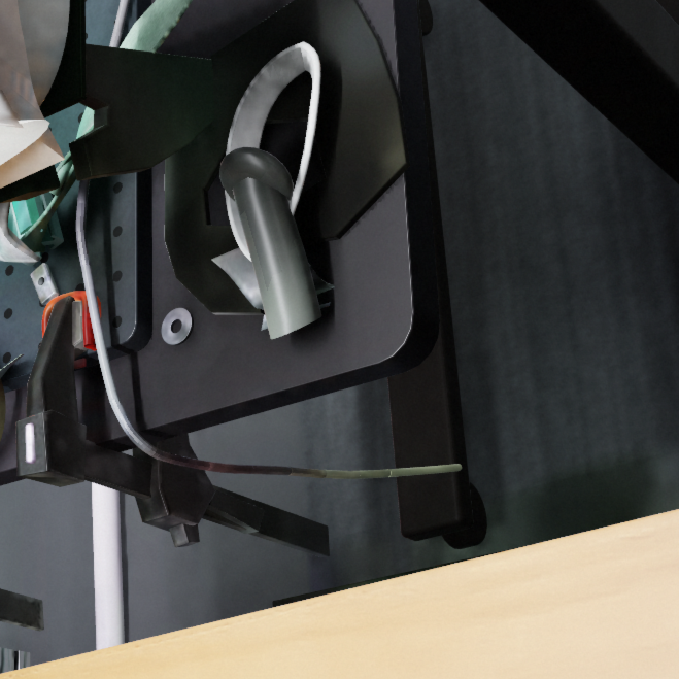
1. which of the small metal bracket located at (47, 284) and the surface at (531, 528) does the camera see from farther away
the surface at (531, 528)
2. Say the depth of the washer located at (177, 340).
roughly 82 cm
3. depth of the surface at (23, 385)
roughly 88 cm
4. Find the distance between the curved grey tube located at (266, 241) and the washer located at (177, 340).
roughly 9 cm
